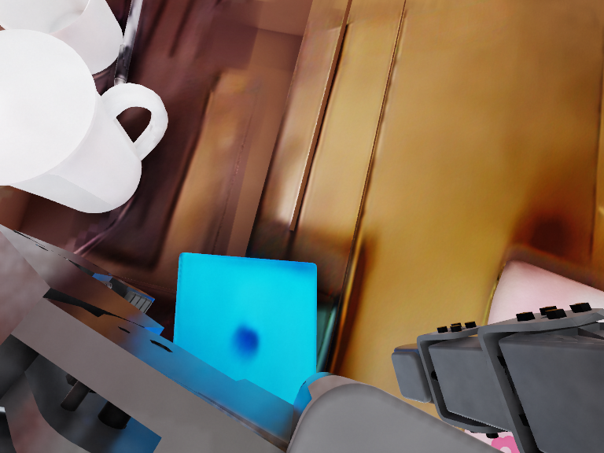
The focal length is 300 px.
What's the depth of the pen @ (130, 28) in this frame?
280 millimetres.
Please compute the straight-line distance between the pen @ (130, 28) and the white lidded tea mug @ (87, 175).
180 millimetres.
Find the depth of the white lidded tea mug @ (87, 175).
187 millimetres.
